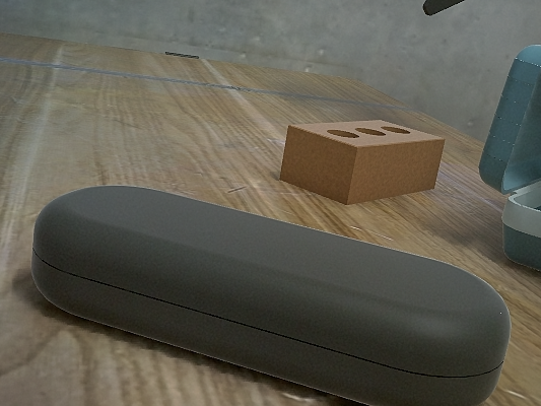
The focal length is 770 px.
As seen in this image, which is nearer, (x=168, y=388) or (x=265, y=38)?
(x=168, y=388)

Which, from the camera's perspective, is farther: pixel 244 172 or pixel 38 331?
pixel 244 172

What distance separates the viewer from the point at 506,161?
0.37 m

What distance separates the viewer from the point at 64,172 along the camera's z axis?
41.4cm

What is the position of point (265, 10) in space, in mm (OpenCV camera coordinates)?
(-7, -262, 1047)

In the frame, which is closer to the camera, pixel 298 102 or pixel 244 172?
pixel 244 172

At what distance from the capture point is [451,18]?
1105 millimetres

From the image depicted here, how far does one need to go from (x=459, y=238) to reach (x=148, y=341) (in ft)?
0.71

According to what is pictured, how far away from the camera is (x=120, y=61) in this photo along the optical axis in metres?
0.86

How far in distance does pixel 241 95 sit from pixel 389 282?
0.55 m

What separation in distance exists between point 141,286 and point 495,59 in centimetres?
100.7

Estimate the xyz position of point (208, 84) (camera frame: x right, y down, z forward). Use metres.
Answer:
(-0.064, -0.122, 0.798)

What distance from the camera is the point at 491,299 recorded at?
0.23m

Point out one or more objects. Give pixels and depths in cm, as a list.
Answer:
- brown brick (367, 172): 44.1 cm
- light blue hinged box (532, 160): 44.6 cm

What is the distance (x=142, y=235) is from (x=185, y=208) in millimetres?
35

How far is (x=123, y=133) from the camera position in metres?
0.52

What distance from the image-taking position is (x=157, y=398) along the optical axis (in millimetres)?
215

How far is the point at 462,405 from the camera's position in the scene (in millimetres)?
219
